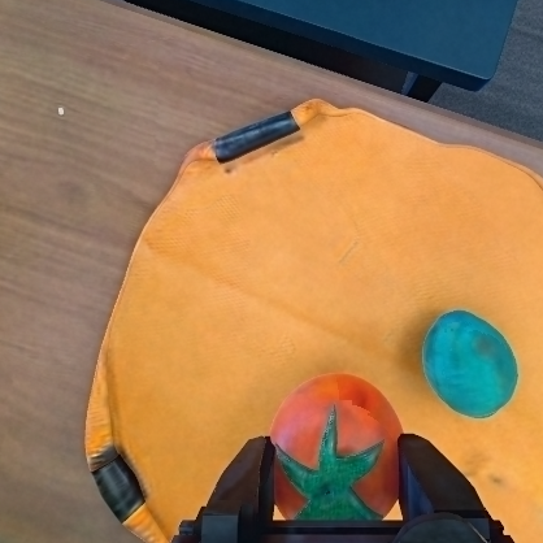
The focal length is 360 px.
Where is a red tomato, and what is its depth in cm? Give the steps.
Location: (317, 439)
Edges: (275, 446), (397, 446)
Size in the image = 397 - 275 = 122 px
True size ≈ 4.8 cm
Depth = focal length × true size / size in the image = 360 × 4.8 / 122 = 14.2 cm
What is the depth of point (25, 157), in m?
0.221
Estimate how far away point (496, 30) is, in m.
0.265
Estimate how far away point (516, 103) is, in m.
0.997
